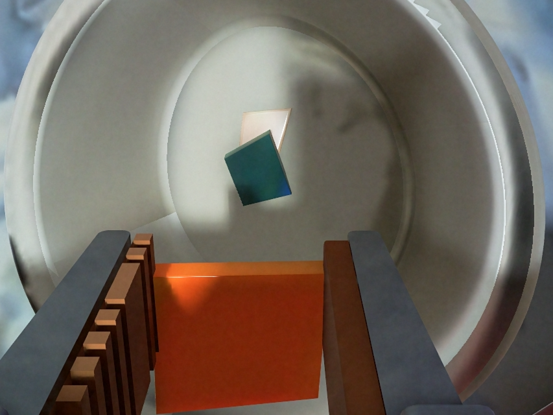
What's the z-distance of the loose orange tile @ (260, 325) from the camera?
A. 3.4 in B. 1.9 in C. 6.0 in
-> A
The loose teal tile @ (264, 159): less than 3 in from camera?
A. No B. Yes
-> A
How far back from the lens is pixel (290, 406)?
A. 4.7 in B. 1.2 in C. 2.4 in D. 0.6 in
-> A
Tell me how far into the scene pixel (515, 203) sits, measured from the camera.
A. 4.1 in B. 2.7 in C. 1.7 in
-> A
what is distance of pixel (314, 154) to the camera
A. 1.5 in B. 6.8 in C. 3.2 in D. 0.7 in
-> B
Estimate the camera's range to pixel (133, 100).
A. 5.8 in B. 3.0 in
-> A
